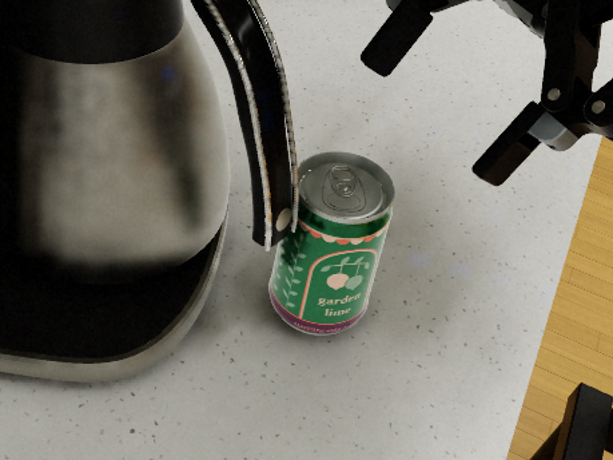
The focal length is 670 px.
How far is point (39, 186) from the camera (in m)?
0.311
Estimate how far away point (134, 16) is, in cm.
28.1
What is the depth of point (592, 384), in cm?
150.7
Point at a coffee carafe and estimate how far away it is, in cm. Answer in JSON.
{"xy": [86, 141], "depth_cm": 29.8}
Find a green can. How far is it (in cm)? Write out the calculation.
Location: (306, 260)
Opposite edges: (308, 334), (354, 154)
Apparent span = √((354 - 308)² + (334 - 154)²) = 186 px
Actual span ≈ 10.1 cm
Depth = focal length × actual span / apparent span = 670 × 10.1 / 186 = 36.4 cm
